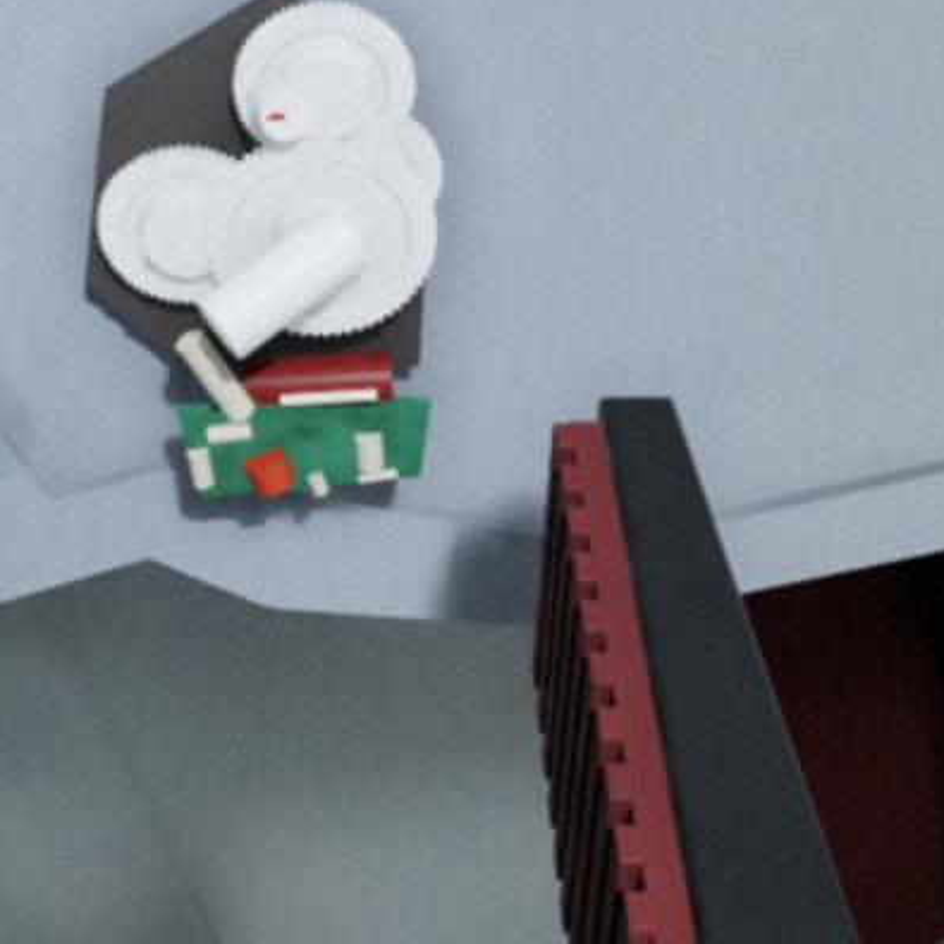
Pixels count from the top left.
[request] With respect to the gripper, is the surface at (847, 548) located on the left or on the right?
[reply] right
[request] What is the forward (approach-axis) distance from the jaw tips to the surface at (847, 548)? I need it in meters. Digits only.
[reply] 0.028
